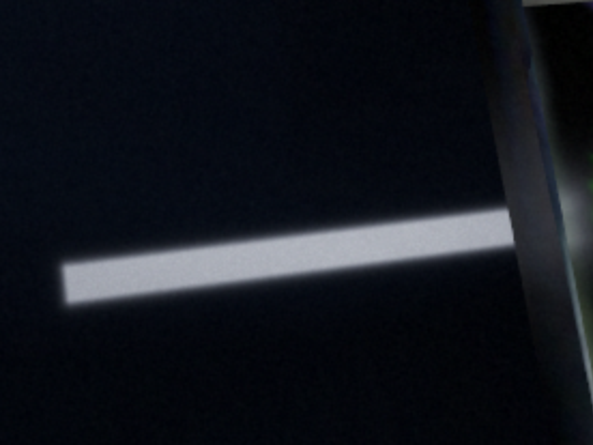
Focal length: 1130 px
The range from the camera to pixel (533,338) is 10 centimeters.
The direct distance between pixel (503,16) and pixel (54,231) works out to 5 centimeters.
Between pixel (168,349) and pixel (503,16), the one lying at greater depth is pixel (503,16).
